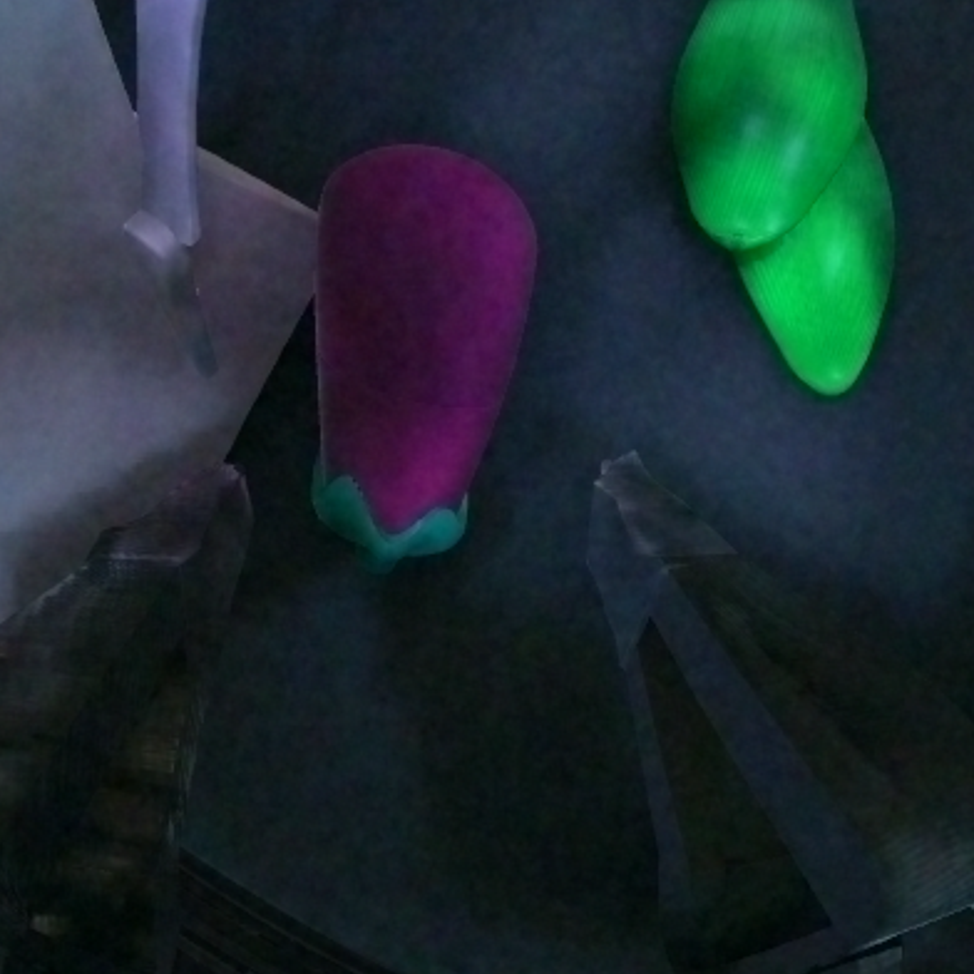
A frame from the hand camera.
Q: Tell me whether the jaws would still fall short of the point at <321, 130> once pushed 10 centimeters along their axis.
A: Nope.
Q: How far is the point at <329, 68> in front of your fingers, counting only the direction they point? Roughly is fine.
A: 3 inches.
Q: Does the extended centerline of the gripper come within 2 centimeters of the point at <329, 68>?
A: Nope.
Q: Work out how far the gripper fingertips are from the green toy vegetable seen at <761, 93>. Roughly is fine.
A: 3 inches.
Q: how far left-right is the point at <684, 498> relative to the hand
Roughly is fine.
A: Right by 2 inches.
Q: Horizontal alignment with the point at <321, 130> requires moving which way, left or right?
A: Left.
